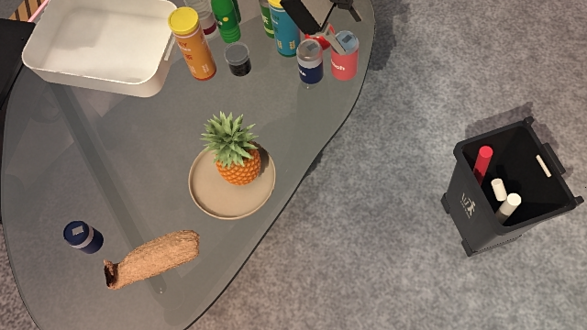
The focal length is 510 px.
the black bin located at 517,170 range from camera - 4.3 ft.
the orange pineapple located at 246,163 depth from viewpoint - 3.5 ft.
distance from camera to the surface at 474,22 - 5.8 ft.
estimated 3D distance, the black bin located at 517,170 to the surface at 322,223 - 1.8 ft.
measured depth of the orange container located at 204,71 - 4.1 ft.
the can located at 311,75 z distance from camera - 4.0 ft.
